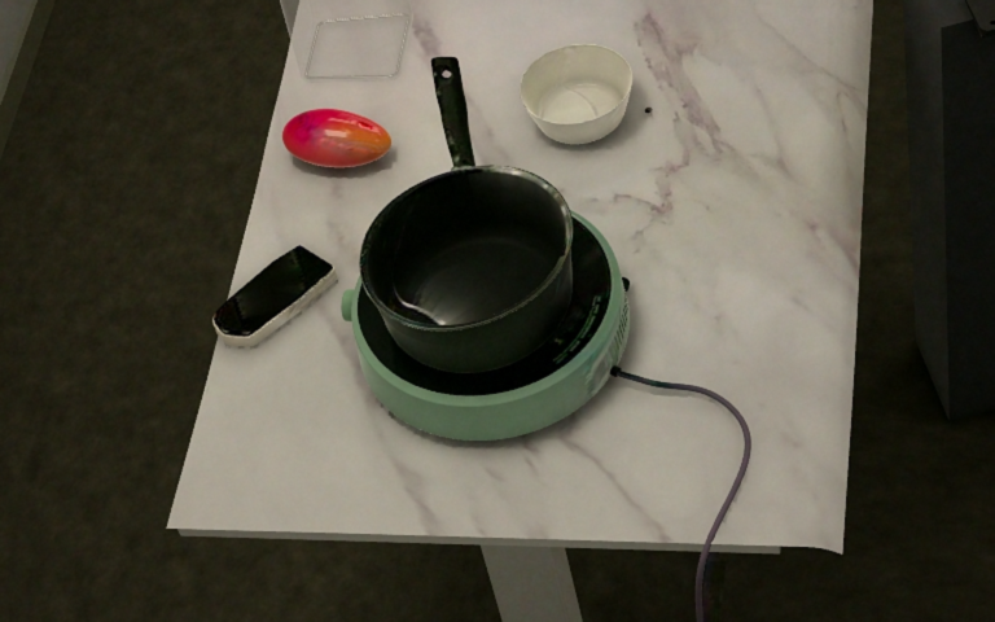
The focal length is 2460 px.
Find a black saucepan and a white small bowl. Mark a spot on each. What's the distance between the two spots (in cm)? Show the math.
Black saucepan: pixel (487, 281), depth ≈ 240.7 cm
White small bowl: pixel (590, 78), depth ≈ 264.2 cm
Gap across the image ≈ 24.6 cm
Depth gap = 264.2 − 240.7 = 23.5 cm
Total distance = √(gap across the image² + depth gap²) = √(24.6² + 23.5²) = 34.0 cm
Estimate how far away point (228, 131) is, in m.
3.707
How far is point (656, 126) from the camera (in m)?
2.595
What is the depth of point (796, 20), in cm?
266.1
